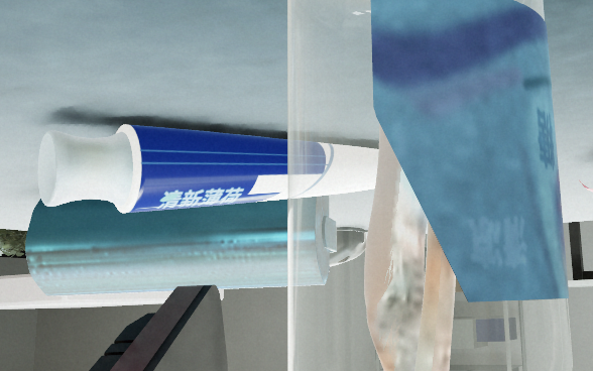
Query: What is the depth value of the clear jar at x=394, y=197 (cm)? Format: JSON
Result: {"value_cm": 13.0}
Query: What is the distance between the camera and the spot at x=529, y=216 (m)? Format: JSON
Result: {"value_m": 0.132}
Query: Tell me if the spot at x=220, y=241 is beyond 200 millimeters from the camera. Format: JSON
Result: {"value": true}
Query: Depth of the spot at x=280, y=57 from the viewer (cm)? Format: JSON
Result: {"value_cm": 23.3}
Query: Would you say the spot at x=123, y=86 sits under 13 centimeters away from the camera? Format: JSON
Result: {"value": false}
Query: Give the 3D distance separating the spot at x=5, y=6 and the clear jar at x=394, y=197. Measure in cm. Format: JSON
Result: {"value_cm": 12.1}
